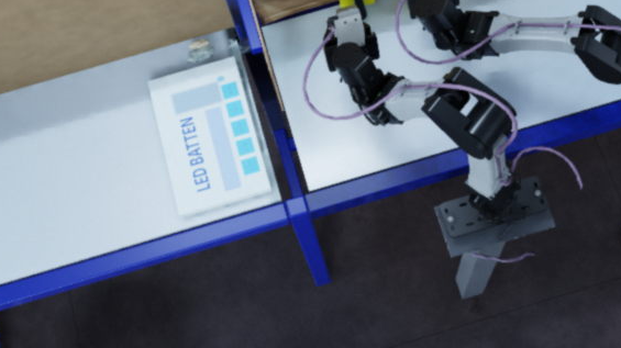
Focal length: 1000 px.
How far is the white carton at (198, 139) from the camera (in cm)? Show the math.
True size: about 18.9 cm
Opposite edges: (163, 149), (253, 124)
Size in pixels = sqrt((253 - 163)^2 + (149 - 124)^2) = 93 px
Distance = focal length * true size / size in pixels = 1000 * 18.9 / 93 = 203.2 cm
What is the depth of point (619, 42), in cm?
174.1
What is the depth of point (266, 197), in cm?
199.9
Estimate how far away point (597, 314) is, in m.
2.585
